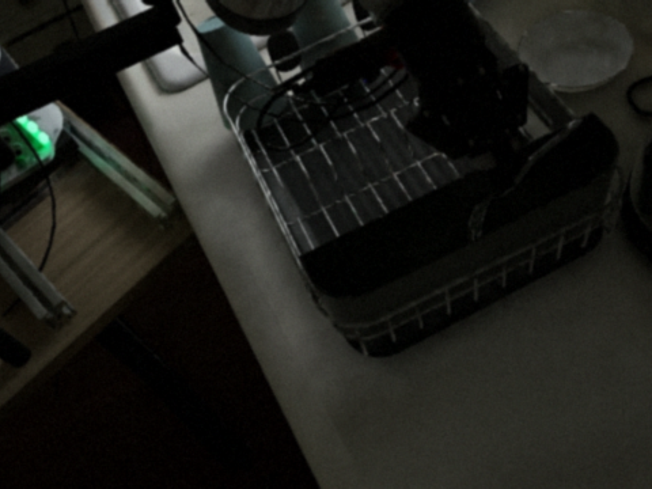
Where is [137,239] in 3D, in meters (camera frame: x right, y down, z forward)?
(-0.271, -0.007, 1.016)

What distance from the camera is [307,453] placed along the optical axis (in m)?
0.72

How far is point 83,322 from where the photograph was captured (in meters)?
0.96

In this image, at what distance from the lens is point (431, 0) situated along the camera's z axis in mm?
585

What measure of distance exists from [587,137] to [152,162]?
5.912 ft

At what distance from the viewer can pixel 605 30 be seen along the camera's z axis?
0.89 meters

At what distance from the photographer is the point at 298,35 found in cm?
88.2

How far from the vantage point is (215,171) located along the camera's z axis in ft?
3.09

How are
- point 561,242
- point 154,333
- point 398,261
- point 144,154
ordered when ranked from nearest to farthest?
point 561,242, point 398,261, point 154,333, point 144,154

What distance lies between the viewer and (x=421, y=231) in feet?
2.26

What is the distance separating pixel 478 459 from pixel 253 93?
0.50m

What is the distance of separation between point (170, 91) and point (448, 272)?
1.931ft

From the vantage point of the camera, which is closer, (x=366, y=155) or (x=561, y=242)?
(x=561, y=242)

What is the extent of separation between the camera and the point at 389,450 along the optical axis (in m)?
0.69

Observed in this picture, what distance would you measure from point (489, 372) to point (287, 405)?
213 mm

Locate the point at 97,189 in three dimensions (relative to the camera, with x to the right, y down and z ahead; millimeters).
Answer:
(-353, -85, 1090)

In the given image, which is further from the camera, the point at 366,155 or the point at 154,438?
the point at 154,438
